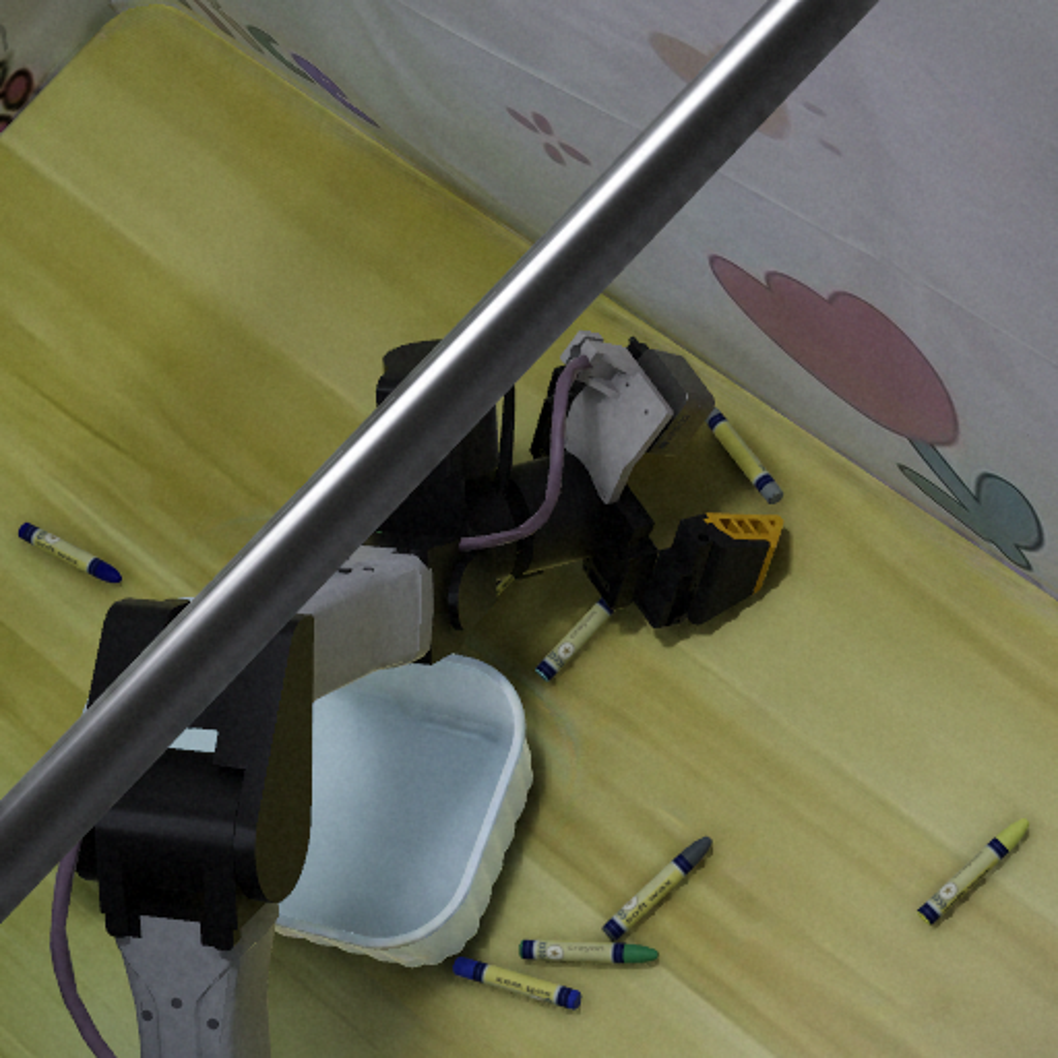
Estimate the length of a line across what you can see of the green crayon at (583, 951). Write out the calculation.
Physical span ≈ 7.3 cm
Edge pixels: (519, 949), (658, 954)
Apparent span = √((658 − 519)² + (954 − 949)²) = 139 px
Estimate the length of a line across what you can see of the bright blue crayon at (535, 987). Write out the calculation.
Physical span ≈ 7.0 cm
Edge pixels: (455, 964), (580, 1001)
Apparent span = √((580 − 455)² + (1001 − 964)²) = 130 px
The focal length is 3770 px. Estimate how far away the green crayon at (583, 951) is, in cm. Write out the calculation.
Depth = focal length × physical span / apparent span = 3770 × 7.3 / 139 = 198.0 cm
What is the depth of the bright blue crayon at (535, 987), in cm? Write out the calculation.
Depth = focal length × physical span / apparent span = 3770 × 7.0 / 130 = 203.0 cm
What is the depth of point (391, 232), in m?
2.163
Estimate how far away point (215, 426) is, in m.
2.135
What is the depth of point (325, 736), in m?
2.021
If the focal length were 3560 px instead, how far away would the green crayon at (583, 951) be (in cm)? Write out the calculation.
Depth = focal length × physical span / apparent span = 3560 × 7.3 / 139 = 187.0 cm
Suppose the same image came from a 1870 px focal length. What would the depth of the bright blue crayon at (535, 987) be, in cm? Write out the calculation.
Depth = focal length × physical span / apparent span = 1870 × 7.0 / 130 = 100.7 cm
